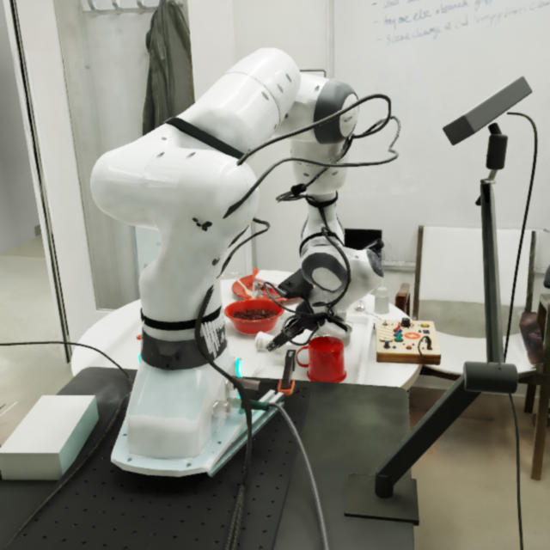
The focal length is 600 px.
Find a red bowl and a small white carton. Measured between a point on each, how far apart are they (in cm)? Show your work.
Red bowl: at (267, 325), depth ≈ 155.3 cm
Small white carton: at (34, 447), depth ≈ 81.8 cm
Offset across the image ≈ 32.8 cm
Depth offset = 155.3 - 81.8 = 73.5 cm
Total distance = sqrt(offset across the image^2 + depth offset^2) = sqrt(32.8^2 + 73.5^2) = 80.5 cm
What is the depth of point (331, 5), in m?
2.29
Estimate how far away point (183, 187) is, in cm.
70.2
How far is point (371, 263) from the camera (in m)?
1.26
